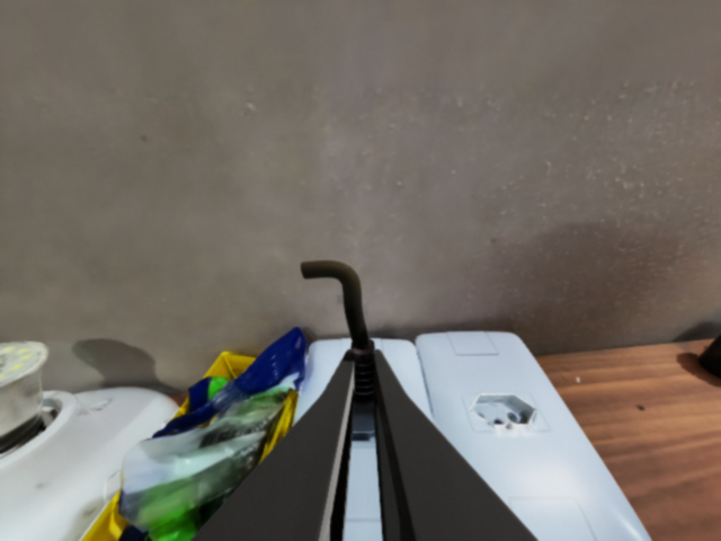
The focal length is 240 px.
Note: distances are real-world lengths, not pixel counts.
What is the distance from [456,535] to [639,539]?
5.57 inches

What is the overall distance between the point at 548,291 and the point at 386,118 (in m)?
0.170

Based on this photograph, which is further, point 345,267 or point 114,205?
point 114,205

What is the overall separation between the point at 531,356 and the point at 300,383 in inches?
6.26

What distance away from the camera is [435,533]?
0.035m

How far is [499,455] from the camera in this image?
0.120 metres

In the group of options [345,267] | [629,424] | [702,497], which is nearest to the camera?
[345,267]

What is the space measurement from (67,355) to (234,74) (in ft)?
0.721

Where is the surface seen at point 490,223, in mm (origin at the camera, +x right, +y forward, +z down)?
(75, 136, -27)

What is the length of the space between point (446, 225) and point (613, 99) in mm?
86

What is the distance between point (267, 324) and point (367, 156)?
0.418 feet

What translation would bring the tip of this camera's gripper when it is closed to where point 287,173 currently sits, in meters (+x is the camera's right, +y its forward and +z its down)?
(-0.035, 0.004, -0.085)

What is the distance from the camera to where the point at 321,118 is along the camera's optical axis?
0.321 feet

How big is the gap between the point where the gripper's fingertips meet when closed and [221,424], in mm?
100

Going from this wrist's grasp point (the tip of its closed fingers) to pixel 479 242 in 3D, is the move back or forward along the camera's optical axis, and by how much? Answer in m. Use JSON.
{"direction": "forward", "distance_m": 0.038}

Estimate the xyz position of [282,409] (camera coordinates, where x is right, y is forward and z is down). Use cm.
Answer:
(-5.4, 16.5, 9.7)

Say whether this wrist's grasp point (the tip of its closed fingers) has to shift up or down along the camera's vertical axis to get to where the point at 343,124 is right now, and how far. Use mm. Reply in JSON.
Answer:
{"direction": "up", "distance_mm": 101}

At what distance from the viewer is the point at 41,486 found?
4.51 inches

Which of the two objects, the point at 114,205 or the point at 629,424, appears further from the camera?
the point at 629,424

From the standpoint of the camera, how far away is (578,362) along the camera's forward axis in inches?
8.78

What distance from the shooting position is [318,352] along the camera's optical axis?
17.0cm

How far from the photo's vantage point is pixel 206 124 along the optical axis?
9.5cm

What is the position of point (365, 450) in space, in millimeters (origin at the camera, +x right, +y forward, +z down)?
(3, 121, 92)

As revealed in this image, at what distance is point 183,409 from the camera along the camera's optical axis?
14.7 cm

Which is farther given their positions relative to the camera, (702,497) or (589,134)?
(702,497)

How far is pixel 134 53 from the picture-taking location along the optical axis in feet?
0.266

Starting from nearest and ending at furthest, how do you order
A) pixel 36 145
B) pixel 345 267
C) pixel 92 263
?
pixel 345 267 → pixel 36 145 → pixel 92 263
